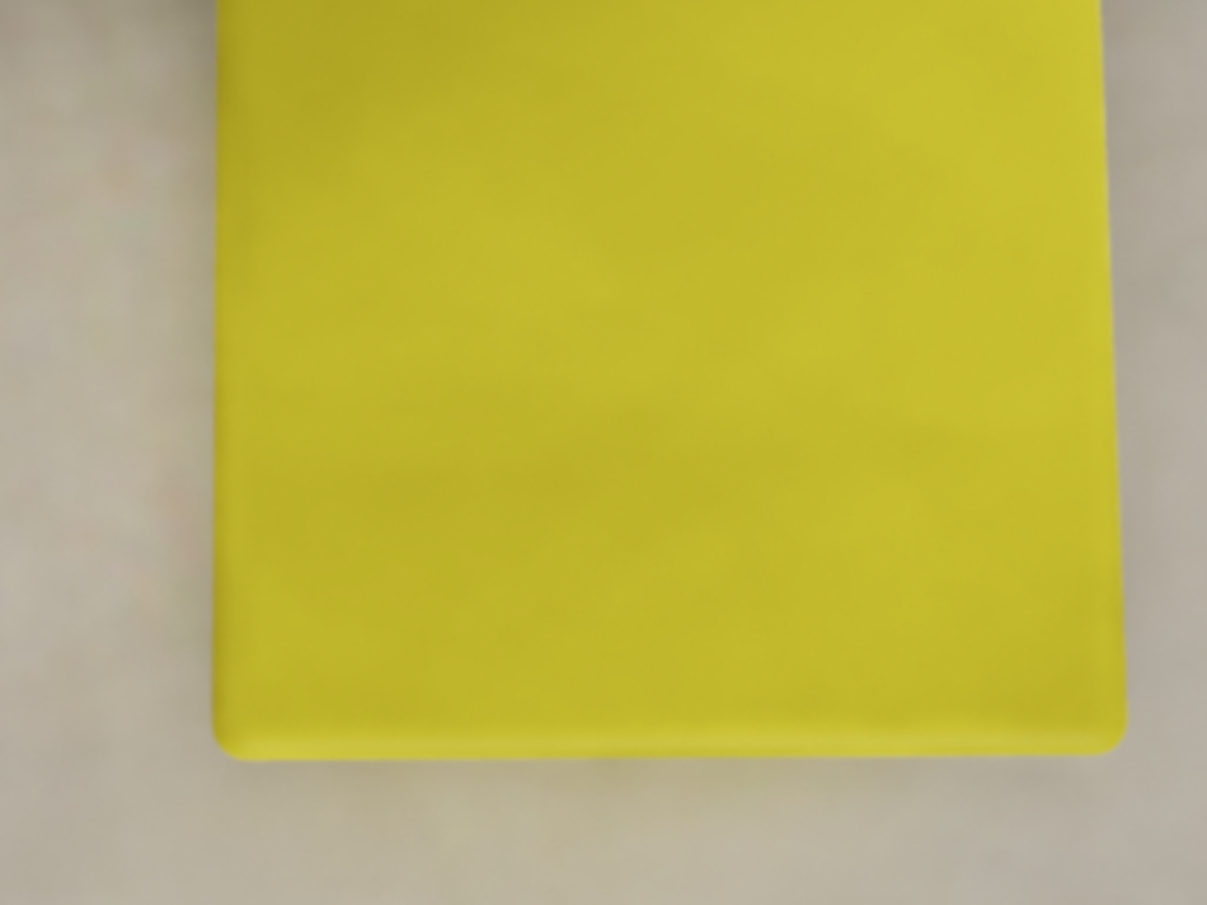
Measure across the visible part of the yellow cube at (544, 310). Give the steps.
Actual size ≈ 6.0 cm
Edges: (213, 312), (1112, 308)
Apparent size = √((1112 - 213)² + (312 - 308)²) = 899 px
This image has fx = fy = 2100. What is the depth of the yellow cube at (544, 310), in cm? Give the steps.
Depth = focal length · actual size / apparent size = 2100 · 6.0 / 899 = 14.0 cm
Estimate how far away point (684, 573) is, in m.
0.138
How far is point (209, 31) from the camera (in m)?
0.204
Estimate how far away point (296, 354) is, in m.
0.139
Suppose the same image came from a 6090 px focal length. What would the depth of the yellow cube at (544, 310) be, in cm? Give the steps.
Depth = focal length · actual size / apparent size = 6090 · 6.0 / 899 = 40.6 cm
